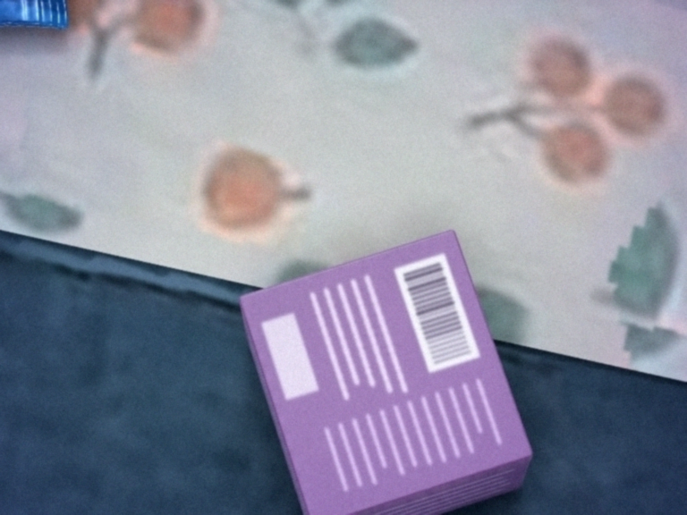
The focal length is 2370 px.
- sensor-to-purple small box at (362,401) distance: 63 cm.
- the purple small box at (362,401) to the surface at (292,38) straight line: 13 cm.
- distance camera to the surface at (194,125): 70 cm.
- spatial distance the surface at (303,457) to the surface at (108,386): 8 cm.
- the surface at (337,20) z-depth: 71 cm.
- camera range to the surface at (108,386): 68 cm.
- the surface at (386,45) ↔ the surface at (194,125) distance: 6 cm.
